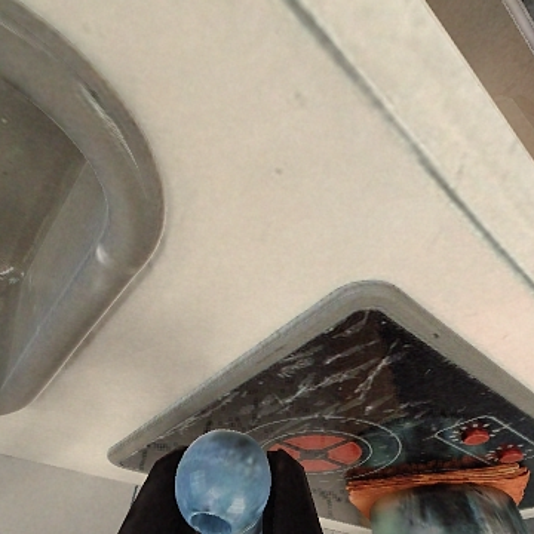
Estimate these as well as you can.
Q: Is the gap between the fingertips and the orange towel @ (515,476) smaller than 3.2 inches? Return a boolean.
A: False
